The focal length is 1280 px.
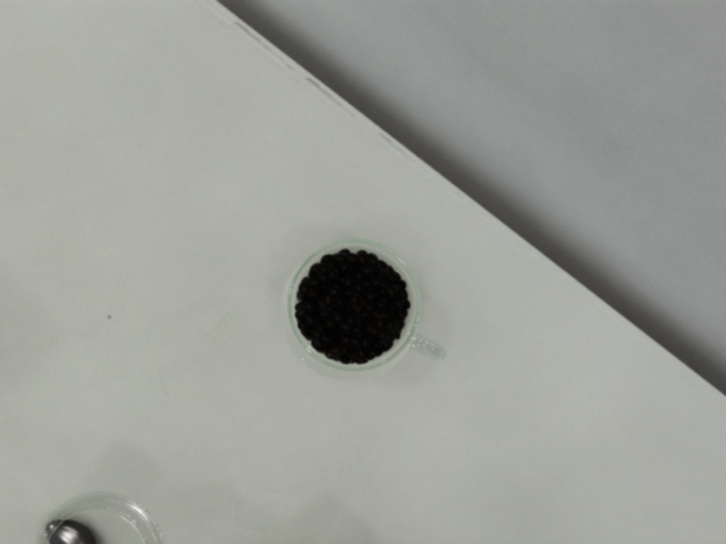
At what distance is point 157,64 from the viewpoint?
3.096 ft

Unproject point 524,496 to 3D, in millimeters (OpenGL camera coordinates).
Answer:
(116, -161, -922)

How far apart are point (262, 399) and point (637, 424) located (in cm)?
27.3

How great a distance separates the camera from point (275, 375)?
3.024 feet

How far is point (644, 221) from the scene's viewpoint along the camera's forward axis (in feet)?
2.678

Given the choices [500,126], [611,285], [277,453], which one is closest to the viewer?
[500,126]

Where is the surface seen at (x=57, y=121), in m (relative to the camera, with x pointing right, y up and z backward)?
(-0.224, 0.110, -0.934)

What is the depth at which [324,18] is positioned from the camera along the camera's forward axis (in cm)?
90.1

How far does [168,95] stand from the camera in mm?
941

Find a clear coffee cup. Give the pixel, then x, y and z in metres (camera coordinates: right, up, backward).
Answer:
(353, 374), at (-0.007, -0.070, -0.873)

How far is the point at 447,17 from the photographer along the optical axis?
2.425 ft

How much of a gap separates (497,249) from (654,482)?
0.202 m

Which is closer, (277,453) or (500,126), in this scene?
(500,126)

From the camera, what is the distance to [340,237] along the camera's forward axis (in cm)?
93.7

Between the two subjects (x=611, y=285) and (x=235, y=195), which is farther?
(x=611, y=285)

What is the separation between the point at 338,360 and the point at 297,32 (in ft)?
0.875

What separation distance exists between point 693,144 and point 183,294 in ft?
1.335

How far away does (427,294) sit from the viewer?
0.936 m
